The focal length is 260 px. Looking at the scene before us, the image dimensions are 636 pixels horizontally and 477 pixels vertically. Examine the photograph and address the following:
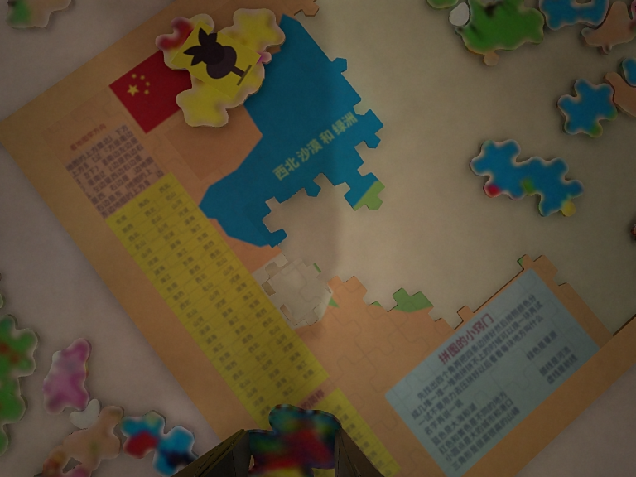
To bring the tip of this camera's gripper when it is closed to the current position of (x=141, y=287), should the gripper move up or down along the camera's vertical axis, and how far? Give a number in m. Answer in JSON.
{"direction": "up", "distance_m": 0.037}

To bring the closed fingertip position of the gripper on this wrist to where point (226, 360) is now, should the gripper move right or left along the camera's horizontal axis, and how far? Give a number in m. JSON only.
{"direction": "left", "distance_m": 0.035}

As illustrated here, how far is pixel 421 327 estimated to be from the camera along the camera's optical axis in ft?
0.428

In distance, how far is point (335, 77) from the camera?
140mm

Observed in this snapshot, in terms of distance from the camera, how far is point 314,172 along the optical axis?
0.136 meters

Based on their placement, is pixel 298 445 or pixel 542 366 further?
pixel 542 366

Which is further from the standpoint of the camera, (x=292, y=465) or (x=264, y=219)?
(x=264, y=219)

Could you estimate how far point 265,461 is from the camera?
0.292ft

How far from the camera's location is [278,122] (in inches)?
5.42

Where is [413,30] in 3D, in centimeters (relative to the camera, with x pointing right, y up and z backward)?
(5.3, 11.5, -14.5)

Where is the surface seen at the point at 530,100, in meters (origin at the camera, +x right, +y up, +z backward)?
(0.116, 0.075, -0.143)

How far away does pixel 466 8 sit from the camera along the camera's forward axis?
0.144 meters

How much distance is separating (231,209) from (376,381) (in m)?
0.112

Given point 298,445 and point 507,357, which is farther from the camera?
point 507,357

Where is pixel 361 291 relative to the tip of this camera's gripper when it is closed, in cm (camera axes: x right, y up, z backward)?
(3.1, 3.5, -4.5)

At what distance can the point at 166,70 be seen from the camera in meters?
0.139

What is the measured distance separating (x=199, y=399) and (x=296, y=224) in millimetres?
97

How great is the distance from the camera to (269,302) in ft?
0.427

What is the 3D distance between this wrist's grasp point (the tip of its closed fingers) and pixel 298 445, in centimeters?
0.9

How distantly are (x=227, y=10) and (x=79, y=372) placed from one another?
0.201m

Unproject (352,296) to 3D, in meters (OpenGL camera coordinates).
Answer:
(0.017, -0.029, -0.131)

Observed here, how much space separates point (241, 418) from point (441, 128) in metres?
0.179

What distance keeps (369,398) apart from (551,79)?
196mm

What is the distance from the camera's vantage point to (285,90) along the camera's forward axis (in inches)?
5.48

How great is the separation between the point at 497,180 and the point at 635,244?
8.1 centimetres
